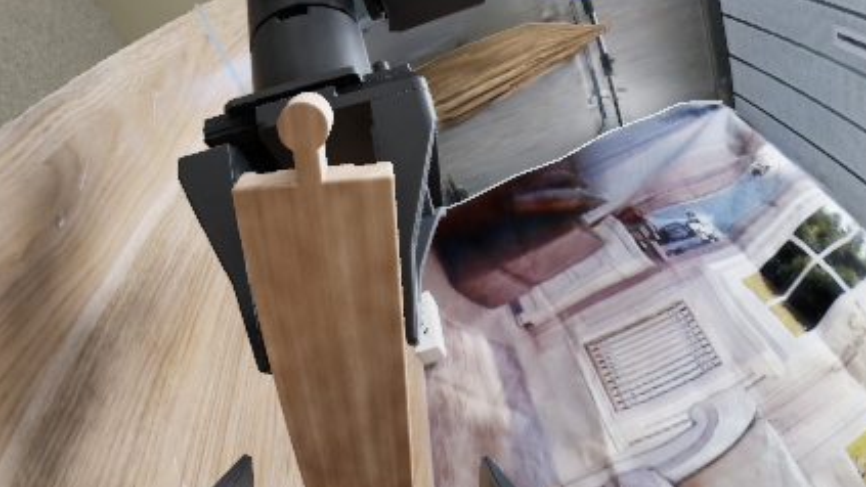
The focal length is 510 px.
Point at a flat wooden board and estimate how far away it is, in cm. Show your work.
Pixel: (332, 346)
Endpoints: (258, 319), (403, 308)
Span in pixels = √((403 − 258)² + (319 − 308)²) = 145 px
Physical span ≈ 3.9 cm
Depth = focal length × physical span ÷ span in pixels = 510 × 3.9 ÷ 145 = 13.7 cm
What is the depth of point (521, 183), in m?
1.122
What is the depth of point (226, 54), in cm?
59.5
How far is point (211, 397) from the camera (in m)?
0.327
